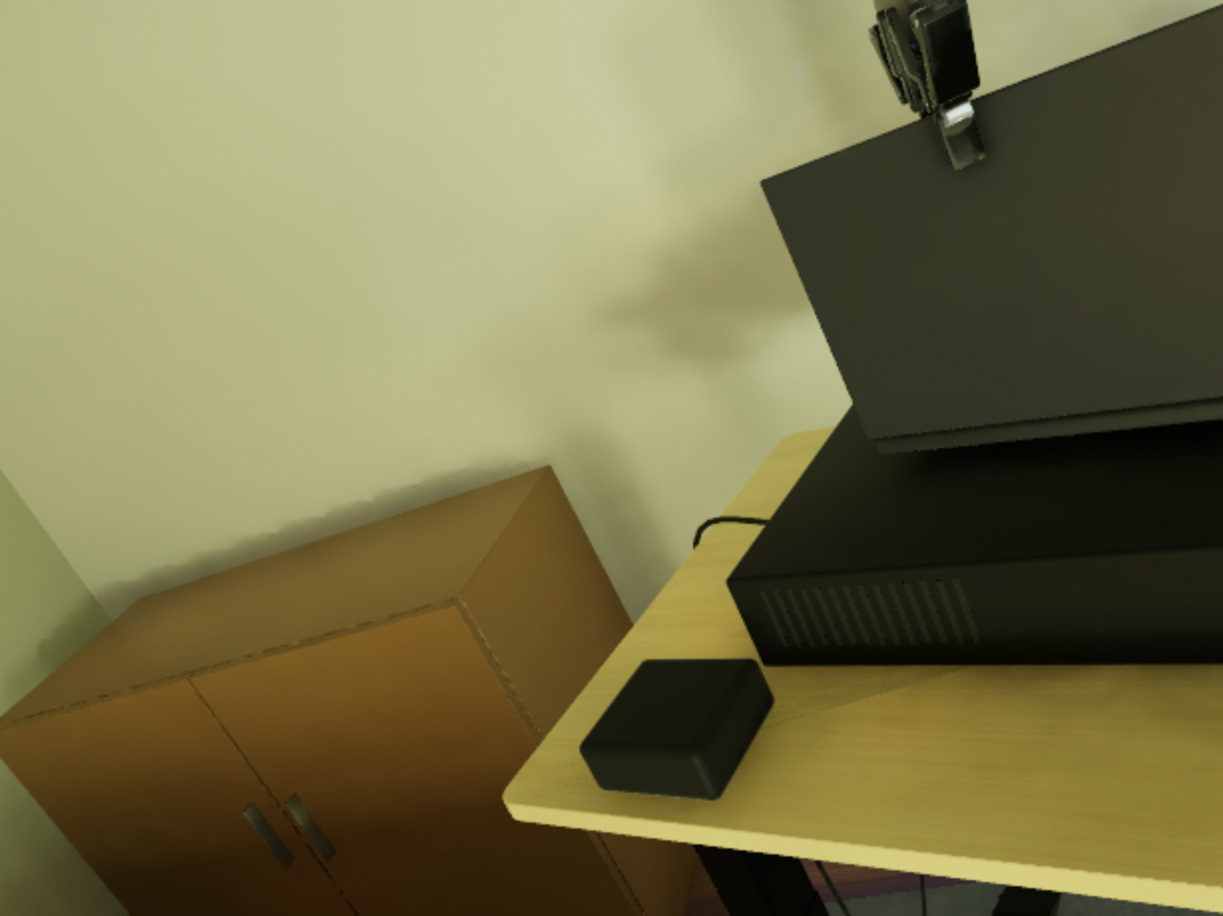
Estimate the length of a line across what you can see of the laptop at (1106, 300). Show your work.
Real size ≈ 24.5 cm
Edges: (1022, 80), (1154, 425)
Apparent size = sqrt((1154 - 1022)^2 + (425 - 80)^2) = 369 px
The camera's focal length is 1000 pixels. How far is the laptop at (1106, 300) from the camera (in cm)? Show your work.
Distance from the camera = focal length * real size / apparent size = 1000 * 24.5 / 369 = 66.4 cm
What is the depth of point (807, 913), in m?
0.950
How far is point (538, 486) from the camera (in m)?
1.765
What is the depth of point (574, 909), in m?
1.685
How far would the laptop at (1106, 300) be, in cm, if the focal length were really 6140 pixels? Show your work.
Distance from the camera = focal length * real size / apparent size = 6140 * 24.5 / 369 = 407.7 cm
